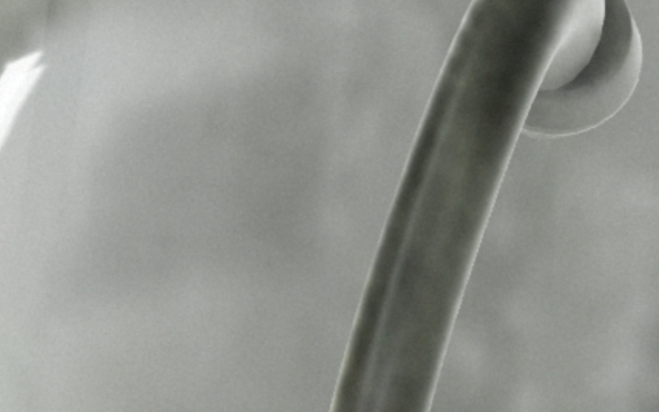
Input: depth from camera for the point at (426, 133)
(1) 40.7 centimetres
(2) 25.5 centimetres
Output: 1
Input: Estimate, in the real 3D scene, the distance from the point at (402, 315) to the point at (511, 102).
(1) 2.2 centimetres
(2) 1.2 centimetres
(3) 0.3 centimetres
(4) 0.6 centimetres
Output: 1
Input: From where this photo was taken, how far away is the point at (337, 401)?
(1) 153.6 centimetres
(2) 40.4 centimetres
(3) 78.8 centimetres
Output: 2
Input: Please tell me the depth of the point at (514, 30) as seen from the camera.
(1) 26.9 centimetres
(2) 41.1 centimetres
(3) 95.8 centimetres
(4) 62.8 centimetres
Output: 2
